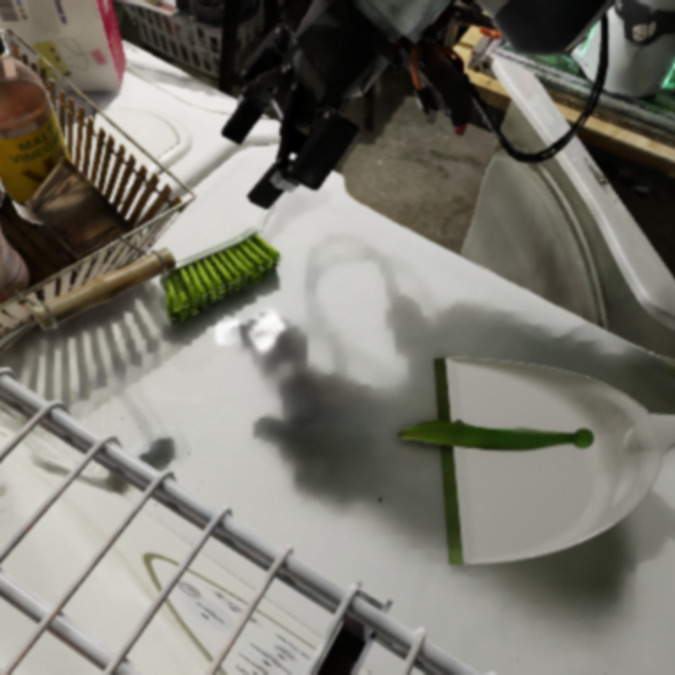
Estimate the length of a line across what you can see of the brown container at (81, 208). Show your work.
True span ≈ 5.6 cm
Endpoints: (55, 235), (99, 190)
Span in the image = sqrt((99 - 55)^2 + (235 - 190)^2) = 63 px
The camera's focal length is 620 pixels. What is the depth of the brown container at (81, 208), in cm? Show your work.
Distance from the camera = focal length * true span / span in the image = 620 * 5.6 / 63 = 55.1 cm
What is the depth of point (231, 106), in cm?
88.8
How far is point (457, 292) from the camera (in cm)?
68.0
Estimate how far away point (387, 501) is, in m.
0.536
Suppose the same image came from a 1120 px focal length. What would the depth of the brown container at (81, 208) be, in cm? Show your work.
Distance from the camera = focal length * true span / span in the image = 1120 * 5.6 / 63 = 99.6 cm
